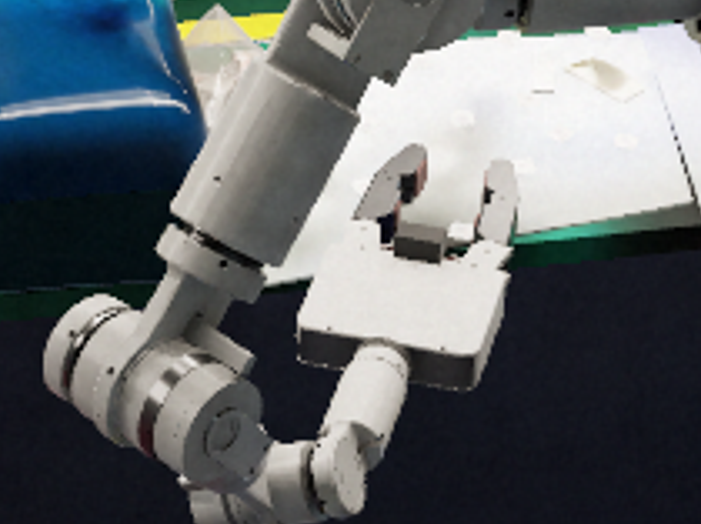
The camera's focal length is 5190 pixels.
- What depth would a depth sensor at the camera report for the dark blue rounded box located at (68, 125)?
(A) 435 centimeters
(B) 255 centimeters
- A
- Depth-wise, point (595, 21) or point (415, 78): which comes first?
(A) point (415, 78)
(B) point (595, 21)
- B
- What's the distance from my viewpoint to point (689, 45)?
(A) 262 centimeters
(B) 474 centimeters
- B
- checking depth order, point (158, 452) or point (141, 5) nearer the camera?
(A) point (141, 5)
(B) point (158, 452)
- B
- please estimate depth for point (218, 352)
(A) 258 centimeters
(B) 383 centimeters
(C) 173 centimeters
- B
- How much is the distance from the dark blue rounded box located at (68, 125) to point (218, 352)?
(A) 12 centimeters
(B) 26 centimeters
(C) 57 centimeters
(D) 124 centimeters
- C
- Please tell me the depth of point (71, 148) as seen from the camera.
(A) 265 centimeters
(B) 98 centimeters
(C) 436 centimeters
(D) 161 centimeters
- C
